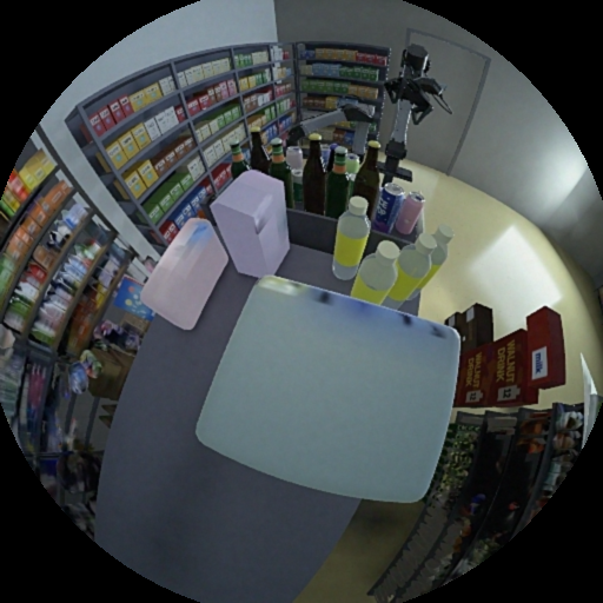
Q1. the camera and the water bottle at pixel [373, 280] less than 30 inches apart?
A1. yes

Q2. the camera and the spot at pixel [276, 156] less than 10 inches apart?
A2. no

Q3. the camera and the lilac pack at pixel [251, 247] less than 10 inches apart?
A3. no

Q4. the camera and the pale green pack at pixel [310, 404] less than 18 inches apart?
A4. yes

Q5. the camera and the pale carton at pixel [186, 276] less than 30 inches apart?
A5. yes

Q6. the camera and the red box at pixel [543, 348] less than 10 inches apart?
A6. no

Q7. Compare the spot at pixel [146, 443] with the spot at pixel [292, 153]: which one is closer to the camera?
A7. the spot at pixel [146, 443]

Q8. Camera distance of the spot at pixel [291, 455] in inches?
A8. 7.8 inches

